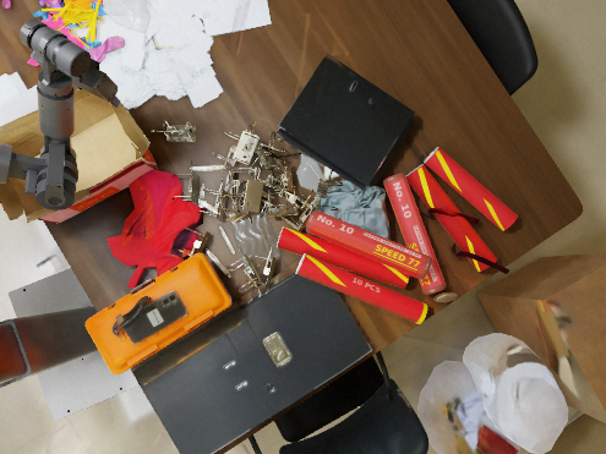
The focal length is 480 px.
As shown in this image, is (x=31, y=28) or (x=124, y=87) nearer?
(x=31, y=28)

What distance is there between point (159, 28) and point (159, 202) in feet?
1.904

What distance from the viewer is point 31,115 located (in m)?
1.383

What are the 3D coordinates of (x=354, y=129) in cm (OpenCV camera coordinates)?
(16.1, -30.5, 148.8)

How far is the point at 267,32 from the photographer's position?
162.3 centimetres

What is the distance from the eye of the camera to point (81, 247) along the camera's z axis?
1546 millimetres

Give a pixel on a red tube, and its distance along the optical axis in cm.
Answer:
(422, 176), 150.9 cm

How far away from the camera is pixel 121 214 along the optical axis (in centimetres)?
155.8

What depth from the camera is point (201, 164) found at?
1.576 meters

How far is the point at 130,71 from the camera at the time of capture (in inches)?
62.31

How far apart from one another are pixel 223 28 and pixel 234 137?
37.6 cm

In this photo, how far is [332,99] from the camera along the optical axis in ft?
4.897

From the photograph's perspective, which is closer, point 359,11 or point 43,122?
point 43,122

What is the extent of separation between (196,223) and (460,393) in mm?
1281

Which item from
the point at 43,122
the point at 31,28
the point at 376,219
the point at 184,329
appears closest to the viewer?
the point at 31,28

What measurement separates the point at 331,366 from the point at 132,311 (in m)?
0.601

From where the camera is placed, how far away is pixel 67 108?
1.068 metres

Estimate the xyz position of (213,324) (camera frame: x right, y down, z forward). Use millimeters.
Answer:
(-273, 301, 1494)

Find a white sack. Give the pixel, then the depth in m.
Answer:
(487, 395), 1.887 m
